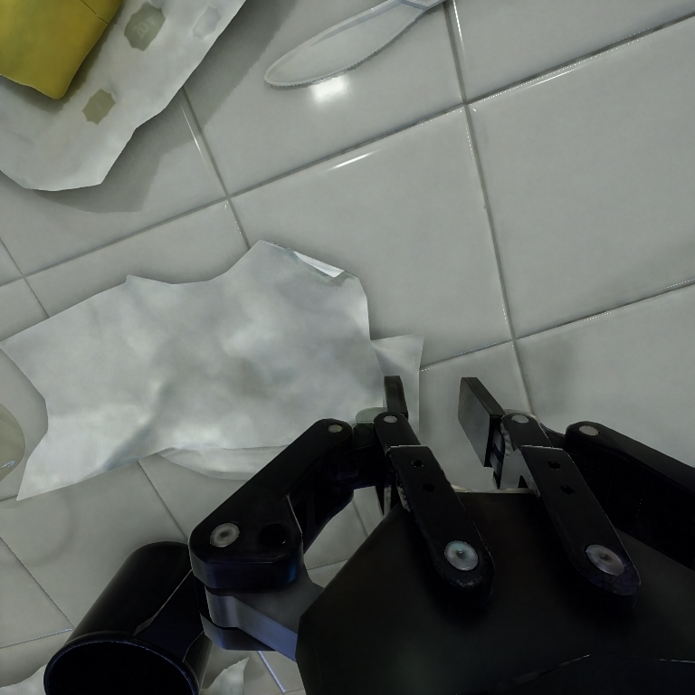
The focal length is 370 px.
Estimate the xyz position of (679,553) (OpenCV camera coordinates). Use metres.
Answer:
(0.085, 0.053, 0.094)

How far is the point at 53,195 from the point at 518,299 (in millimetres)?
225

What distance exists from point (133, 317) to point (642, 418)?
0.272m

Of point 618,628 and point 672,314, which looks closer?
point 618,628

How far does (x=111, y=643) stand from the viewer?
0.724ft

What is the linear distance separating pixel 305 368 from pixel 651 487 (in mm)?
136

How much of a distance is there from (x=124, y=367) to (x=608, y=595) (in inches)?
7.83

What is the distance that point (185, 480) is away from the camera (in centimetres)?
21.7

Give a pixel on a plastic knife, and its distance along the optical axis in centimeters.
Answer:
(372, 24), 14.5 centimeters

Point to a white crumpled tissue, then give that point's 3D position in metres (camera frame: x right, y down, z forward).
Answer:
(267, 318), at (-0.039, -0.014, 0.177)

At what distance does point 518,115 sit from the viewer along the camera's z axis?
0.156 metres

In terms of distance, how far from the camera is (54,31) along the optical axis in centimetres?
13.3

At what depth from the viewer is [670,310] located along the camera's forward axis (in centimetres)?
18.2

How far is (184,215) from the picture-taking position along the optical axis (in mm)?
172

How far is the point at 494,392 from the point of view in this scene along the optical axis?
7.76 inches

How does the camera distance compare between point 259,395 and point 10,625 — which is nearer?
point 259,395

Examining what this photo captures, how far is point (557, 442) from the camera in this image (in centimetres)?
11.8

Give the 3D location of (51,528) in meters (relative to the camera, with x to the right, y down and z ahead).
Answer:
(-0.186, 0.113, 0.229)

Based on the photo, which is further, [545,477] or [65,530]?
[65,530]
